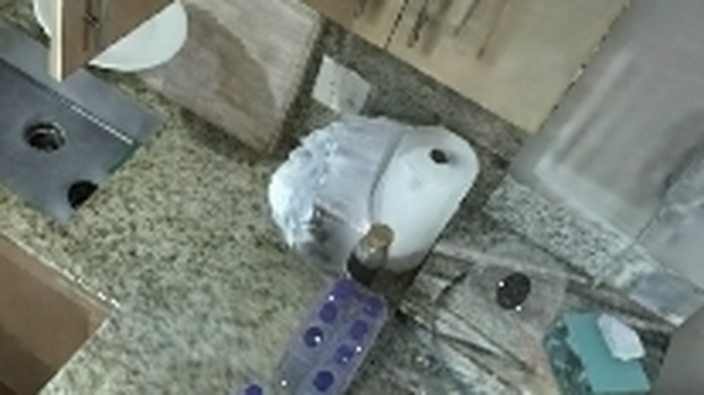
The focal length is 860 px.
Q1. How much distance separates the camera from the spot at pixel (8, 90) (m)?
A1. 2.07

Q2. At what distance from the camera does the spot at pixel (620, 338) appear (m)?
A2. 1.58

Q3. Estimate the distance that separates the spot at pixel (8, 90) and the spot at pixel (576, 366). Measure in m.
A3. 1.46

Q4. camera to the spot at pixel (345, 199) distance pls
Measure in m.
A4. 1.75

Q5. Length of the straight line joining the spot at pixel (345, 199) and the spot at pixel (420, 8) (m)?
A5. 0.54

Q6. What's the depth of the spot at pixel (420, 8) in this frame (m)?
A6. 1.30

